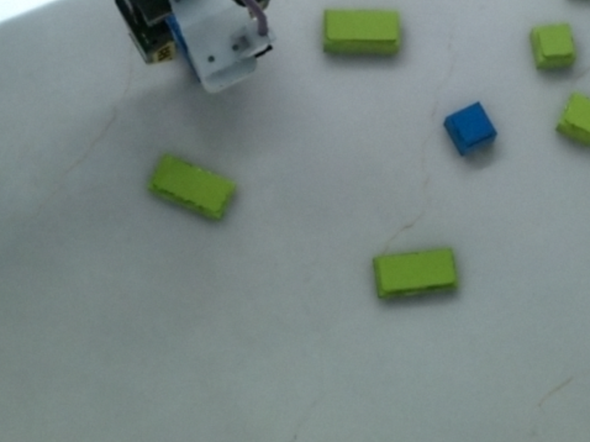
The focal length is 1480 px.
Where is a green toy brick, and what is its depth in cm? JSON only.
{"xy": [189, 188], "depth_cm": 118.2}
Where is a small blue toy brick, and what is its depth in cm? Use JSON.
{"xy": [472, 117], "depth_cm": 121.0}
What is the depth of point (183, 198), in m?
1.18
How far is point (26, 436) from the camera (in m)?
1.11
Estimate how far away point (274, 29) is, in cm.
125.8
